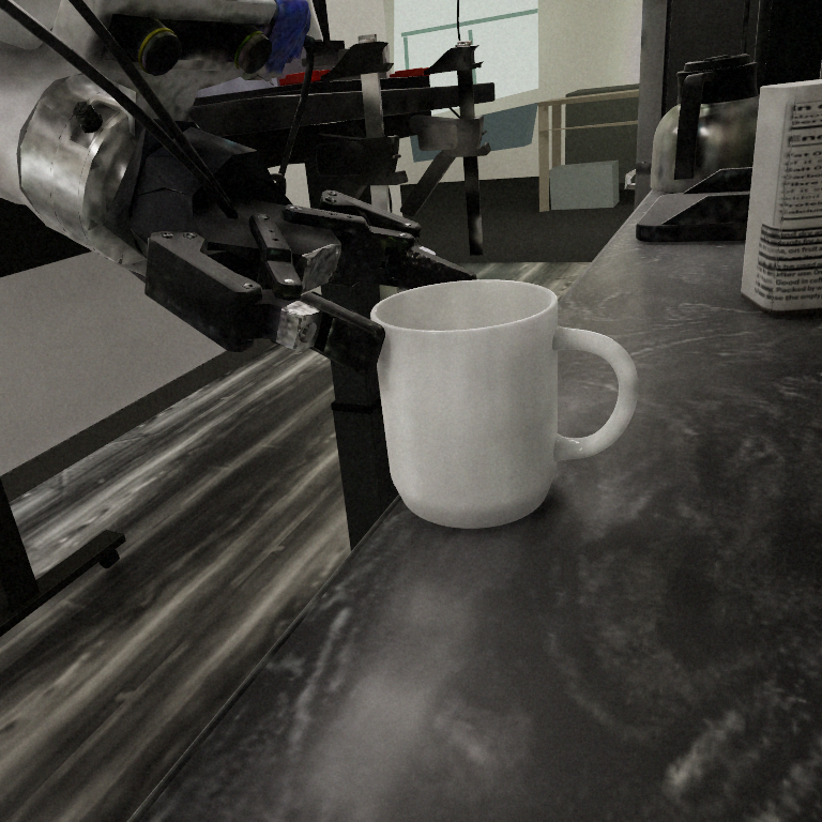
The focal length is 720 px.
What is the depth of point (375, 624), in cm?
26.1
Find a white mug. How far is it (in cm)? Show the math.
Position in the image: (470, 447)
Endpoints: (383, 415), (638, 383)
Size in the image = √((638 − 383)² + (415 − 383)²) = 257 px
Real size ≈ 10.3 cm
Distance from the camera = focal length × real size ÷ size in the image = 720 × 10.3 ÷ 257 = 28.9 cm
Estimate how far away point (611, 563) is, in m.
0.277
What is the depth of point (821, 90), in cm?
45.1
